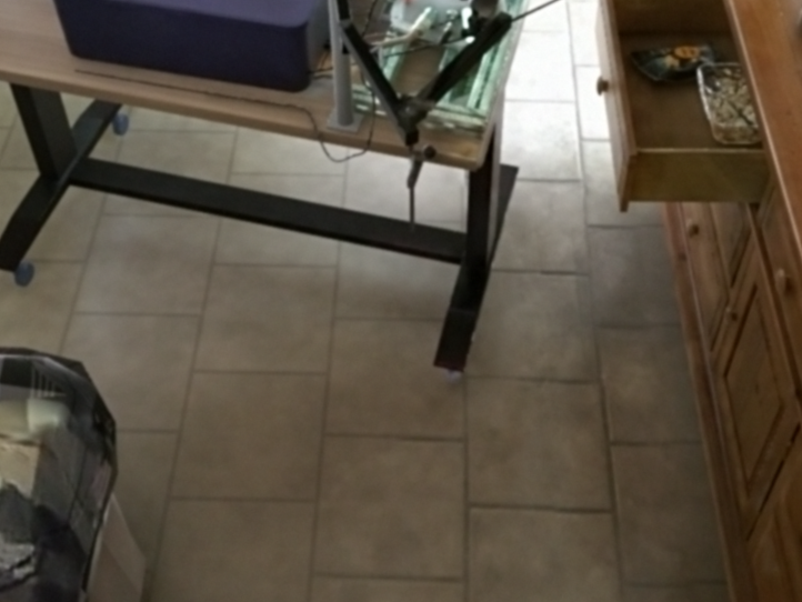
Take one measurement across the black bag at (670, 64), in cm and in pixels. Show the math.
Physical size ≈ 16.1 cm
Endpoints: (639, 68), (718, 60)
Apparent size = √((718 − 639)² + (68 − 60)²) = 79 px
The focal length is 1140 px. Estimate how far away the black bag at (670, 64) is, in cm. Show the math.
Distance from the camera = focal length × physical size / apparent size = 1140 × 16.1 / 79 = 232.3 cm
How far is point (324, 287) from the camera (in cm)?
274.7
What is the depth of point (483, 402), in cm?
252.4
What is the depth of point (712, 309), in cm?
240.8
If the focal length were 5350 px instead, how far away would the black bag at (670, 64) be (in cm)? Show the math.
Distance from the camera = focal length × physical size / apparent size = 5350 × 16.1 / 79 = 1090.3 cm
